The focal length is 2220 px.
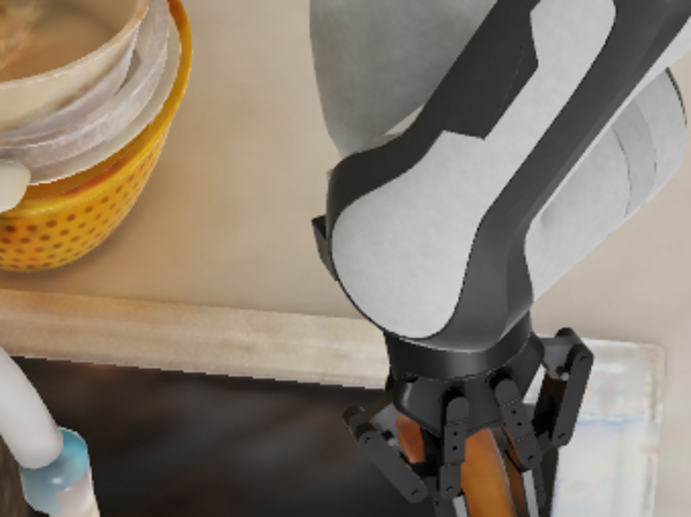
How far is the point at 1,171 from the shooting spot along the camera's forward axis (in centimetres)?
131.4

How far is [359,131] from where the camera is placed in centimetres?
101.6

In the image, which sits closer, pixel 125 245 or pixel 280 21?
pixel 125 245

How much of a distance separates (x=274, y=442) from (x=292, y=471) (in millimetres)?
29

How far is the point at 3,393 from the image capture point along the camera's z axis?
92.5 centimetres

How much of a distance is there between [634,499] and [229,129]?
403 millimetres

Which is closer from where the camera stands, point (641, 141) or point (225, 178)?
point (641, 141)

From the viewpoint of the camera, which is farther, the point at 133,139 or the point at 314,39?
the point at 133,139

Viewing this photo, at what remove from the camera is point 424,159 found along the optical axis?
88.3 cm

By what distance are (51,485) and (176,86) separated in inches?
18.38

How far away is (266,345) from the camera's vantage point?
4.466ft

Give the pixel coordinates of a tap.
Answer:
[33,442]

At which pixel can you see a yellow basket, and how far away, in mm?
(35, 247), 1367 mm

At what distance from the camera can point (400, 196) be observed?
89.5 centimetres

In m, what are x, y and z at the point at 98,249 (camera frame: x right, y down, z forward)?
(-0.158, -0.006, 1.426)

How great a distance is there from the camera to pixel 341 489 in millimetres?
1412

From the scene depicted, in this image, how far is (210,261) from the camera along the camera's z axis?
1.412 m

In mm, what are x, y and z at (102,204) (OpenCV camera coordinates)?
(-148, -33, 1361)

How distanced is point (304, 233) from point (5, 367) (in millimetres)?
518
